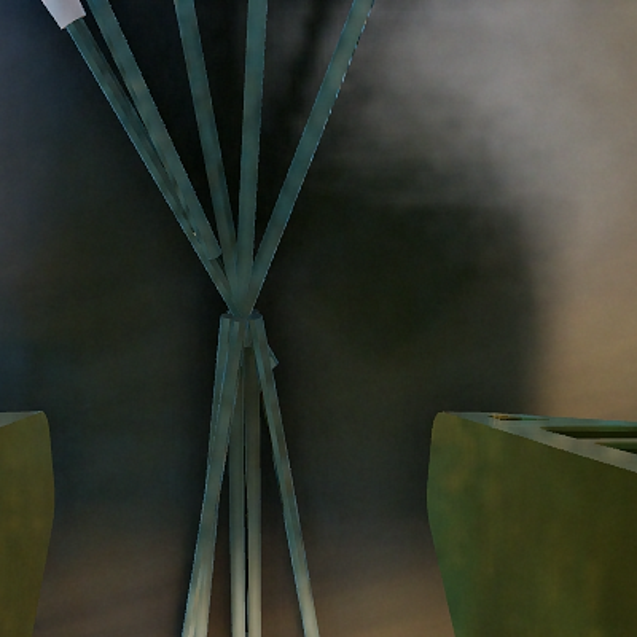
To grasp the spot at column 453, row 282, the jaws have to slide right.
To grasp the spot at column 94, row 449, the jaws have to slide left.
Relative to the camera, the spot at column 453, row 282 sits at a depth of 0.10 m.
